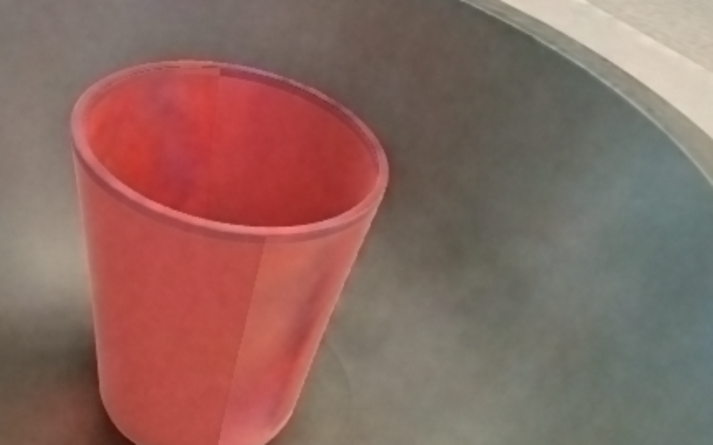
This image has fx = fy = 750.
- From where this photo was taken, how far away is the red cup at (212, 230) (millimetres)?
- Approximately 89 mm.
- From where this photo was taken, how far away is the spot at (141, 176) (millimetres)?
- Approximately 122 mm.
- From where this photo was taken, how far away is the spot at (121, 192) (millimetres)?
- Approximately 90 mm.
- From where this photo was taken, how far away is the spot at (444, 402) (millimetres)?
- Approximately 138 mm.
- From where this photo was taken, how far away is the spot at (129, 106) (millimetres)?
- Approximately 114 mm.
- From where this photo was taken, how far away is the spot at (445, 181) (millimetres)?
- Approximately 165 mm.
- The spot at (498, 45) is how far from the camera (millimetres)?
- Approximately 157 mm.
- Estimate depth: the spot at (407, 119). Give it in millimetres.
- Approximately 168 mm.
